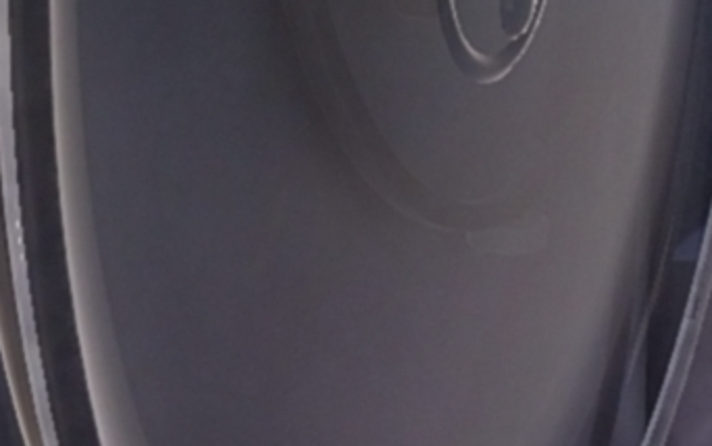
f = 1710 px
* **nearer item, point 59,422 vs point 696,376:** point 59,422
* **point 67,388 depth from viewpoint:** 0.141 metres
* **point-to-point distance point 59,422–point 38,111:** 0.027 metres
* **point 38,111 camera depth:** 0.132 metres
